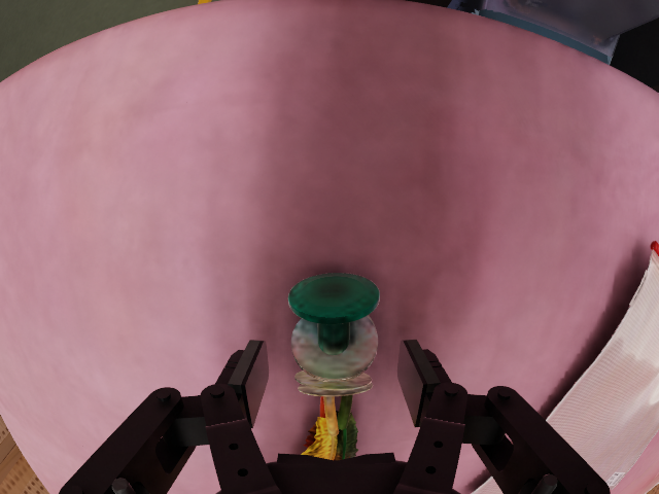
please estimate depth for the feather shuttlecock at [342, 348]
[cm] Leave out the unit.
12.6
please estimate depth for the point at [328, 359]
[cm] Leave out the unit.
12.4
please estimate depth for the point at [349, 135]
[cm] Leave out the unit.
13.5
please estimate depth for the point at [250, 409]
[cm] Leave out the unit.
10.1
